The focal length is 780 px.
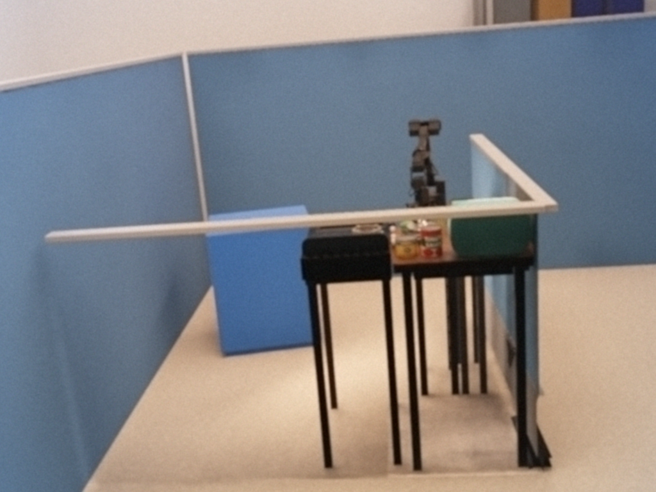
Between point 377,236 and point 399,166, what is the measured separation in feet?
6.110

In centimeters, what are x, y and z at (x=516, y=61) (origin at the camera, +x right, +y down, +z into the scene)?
(94.6, -92.7, 393.2)

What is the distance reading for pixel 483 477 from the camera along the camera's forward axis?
7.907 ft

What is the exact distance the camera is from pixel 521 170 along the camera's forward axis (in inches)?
160.75

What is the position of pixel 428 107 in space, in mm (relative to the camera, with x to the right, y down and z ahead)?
(518, -713, 4035)

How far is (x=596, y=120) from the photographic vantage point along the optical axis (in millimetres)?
3979

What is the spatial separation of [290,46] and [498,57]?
1053mm

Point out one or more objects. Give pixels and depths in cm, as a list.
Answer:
- pineapple can (405, 250): 230.2 cm
- tomato sauce can (435, 244): 228.5 cm

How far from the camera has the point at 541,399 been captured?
2.855 m

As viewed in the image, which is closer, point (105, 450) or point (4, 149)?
point (4, 149)

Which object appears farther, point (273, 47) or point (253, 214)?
point (273, 47)

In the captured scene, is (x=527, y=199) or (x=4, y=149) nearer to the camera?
(x=4, y=149)

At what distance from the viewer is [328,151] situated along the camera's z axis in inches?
163.22

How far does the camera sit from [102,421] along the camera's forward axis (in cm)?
270.9

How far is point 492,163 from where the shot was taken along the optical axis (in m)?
2.849

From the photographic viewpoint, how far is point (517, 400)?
2379 mm

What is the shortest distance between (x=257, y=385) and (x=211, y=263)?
55.4cm

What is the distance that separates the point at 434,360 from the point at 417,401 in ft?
2.809
